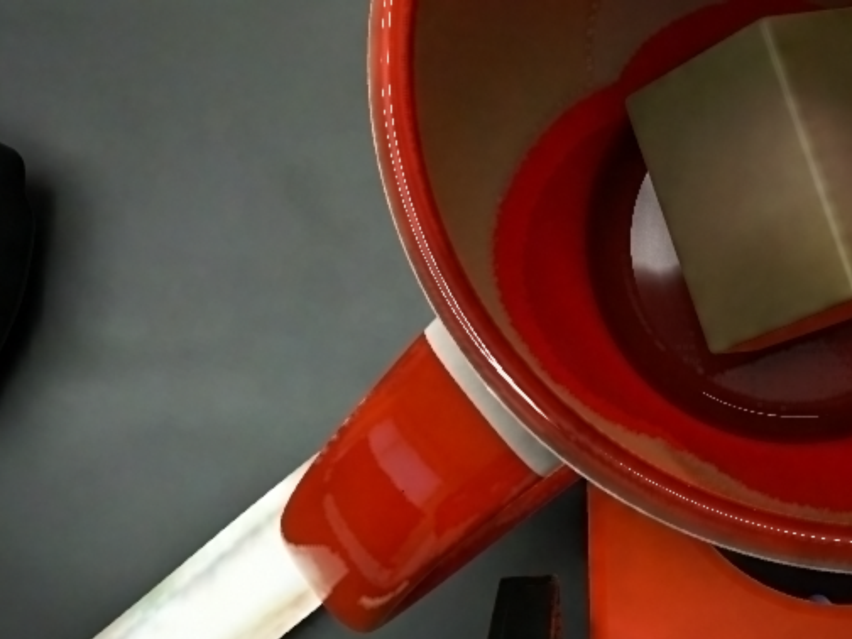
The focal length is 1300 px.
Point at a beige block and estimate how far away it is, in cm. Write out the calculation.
Position in the image: (813, 193)
Edges: (749, 23), (850, 317)
Size in the image = √((850 − 749)² + (317 − 23)²) = 311 px
Real size ≈ 4.3 cm
Depth = focal length × real size ÷ size in the image = 1300 × 4.3 ÷ 311 = 18.0 cm
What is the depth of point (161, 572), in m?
0.228
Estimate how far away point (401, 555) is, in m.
0.133
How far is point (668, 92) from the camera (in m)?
0.184
